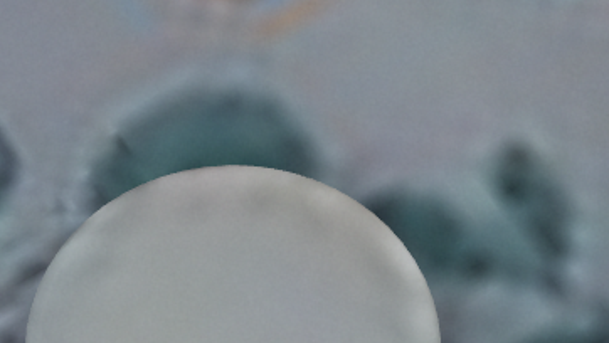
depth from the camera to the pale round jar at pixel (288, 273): 32.4cm.
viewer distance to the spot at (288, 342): 31.9cm.
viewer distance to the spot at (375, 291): 32.3cm.
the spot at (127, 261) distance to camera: 32.4cm.
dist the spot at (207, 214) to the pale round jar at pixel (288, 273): 1.4cm.
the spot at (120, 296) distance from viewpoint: 32.2cm.
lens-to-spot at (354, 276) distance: 32.3cm.
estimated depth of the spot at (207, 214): 32.7cm.
